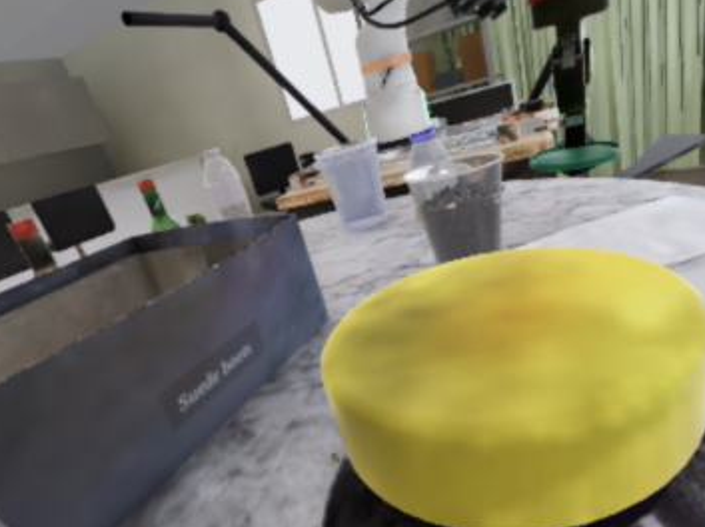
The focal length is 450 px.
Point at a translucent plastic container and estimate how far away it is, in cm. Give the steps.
Pixel: (360, 172)
Opposite edges: (346, 150), (369, 227)
Span in the image = √((369 - 346)² + (227 - 150)²) = 80 px
Real span ≈ 13.5 cm
Depth = focal length · real span / span in the image = 450 · 13.5 / 80 = 75.9 cm
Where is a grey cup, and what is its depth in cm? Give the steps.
Pixel: (456, 208)
Opposite edges: (419, 217), (500, 198)
Span in the image = √((500 - 419)² + (217 - 198)²) = 83 px
Real span ≈ 7.7 cm
Depth = focal length · real span / span in the image = 450 · 7.7 / 83 = 41.7 cm
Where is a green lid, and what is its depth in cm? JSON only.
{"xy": [606, 150], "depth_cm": 46.1}
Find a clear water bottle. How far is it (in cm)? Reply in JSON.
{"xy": [220, 174], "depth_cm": 79.1}
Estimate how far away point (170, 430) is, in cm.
30.9
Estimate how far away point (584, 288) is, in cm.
7.1
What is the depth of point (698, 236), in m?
0.43
